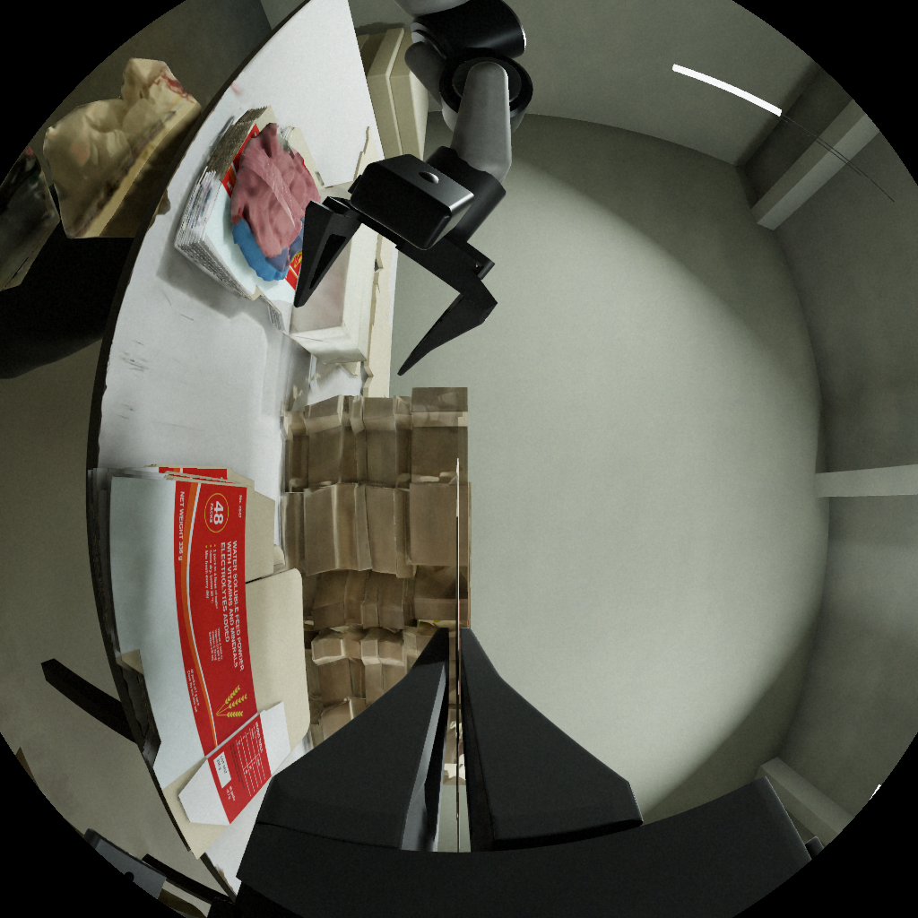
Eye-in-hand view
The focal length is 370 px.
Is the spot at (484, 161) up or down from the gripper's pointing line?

up

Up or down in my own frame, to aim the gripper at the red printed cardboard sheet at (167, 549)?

down

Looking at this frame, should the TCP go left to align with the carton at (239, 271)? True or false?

true

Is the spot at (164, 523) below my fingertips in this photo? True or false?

false

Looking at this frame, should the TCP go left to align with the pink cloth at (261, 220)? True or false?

true

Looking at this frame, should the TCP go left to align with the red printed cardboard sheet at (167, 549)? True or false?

true

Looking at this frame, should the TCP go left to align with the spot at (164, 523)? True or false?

true

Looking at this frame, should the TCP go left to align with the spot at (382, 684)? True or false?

true

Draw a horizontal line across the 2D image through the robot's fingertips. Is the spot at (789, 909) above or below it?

below

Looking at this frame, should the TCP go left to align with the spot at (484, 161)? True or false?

false

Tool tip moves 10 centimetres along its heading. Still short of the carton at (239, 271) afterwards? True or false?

true

